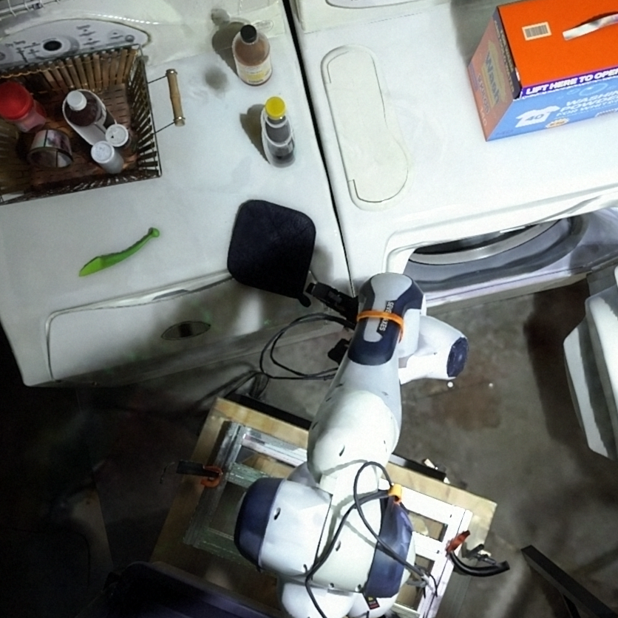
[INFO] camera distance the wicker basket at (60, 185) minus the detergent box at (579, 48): 0.29 metres.
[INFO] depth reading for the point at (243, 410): 1.73 metres.
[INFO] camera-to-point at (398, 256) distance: 1.72 metres.
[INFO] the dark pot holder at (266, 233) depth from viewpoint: 1.67 metres.
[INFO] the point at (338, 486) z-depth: 1.02 metres.
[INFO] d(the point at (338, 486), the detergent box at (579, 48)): 0.84 metres.
